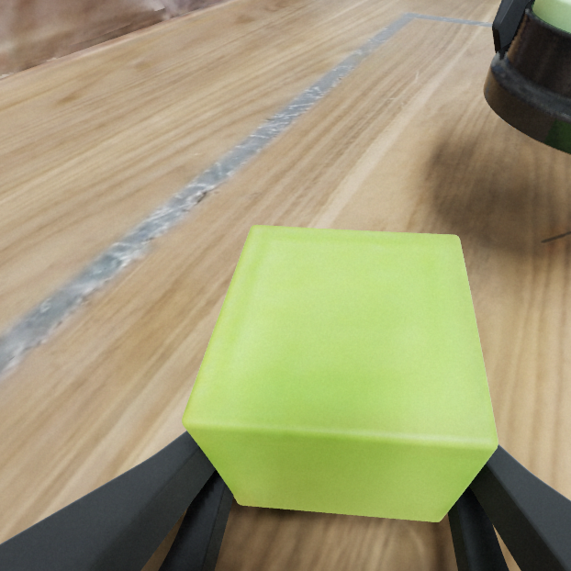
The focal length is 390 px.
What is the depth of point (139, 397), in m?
0.142
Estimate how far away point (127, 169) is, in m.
0.246
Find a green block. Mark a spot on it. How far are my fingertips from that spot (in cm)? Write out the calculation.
Where the fingertips would meet: pixel (342, 419), depth ~ 10.8 cm
Green block: pixel (370, 325), depth ~ 8.2 cm
Forward = object depth - fingertip depth = 8.2 - 10.8 = -2.6 cm
Right of the fingertips ~ 0.6 cm
Down from the fingertips ~ -2.9 cm
Total distance = sqrt(forward**2 + right**2 + down**2) = sqrt((-2.6)**2 + 0.6**2 + (-2.9)**2) = 3.9 cm
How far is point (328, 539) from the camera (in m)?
0.112
